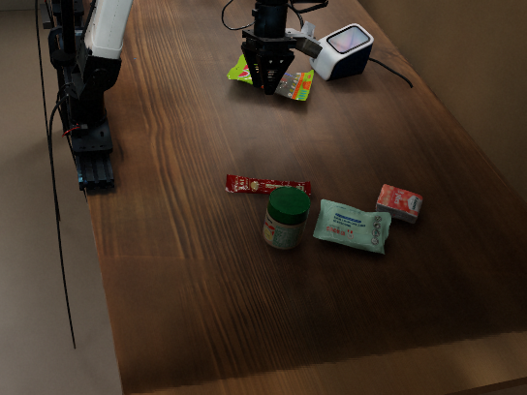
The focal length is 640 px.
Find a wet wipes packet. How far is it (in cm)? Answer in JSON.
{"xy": [348, 229], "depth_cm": 106.5}
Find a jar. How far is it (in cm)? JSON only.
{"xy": [285, 236], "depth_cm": 102.6}
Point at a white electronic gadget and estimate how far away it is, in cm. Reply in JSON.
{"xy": [339, 61], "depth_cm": 139.0}
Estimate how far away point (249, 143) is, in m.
1.247
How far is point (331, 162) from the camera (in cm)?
122.9
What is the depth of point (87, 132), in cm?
113.4
